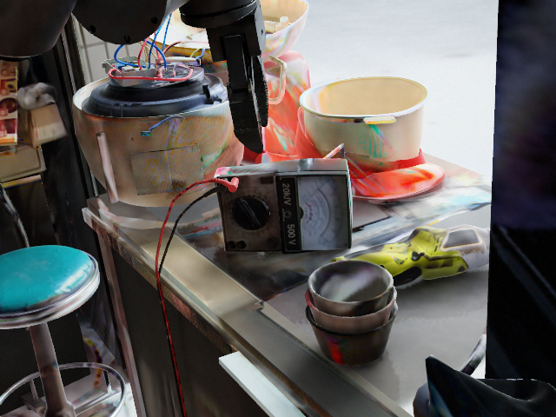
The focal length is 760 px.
Query: In this picture, how far from the camera is the cream round container near 332,121?
Result: 41.6in.
Query: How far is the grey analog multimeter near 312,221 from me, looking through this camera?
Result: 37.0in.
Query: What depth does the camera see the teal round stool near 31,303 at?
Result: 61.9in.
Query: Can you tell me which is farther away, the point at 300,146 or the small round tub near 367,344?
Result: The point at 300,146.
Query: Tell me the distance from the viewpoint to the point at 307,221.
Result: 37.0in.
Query: From the camera, how far is the point at 173,40?
Result: 48.5in.
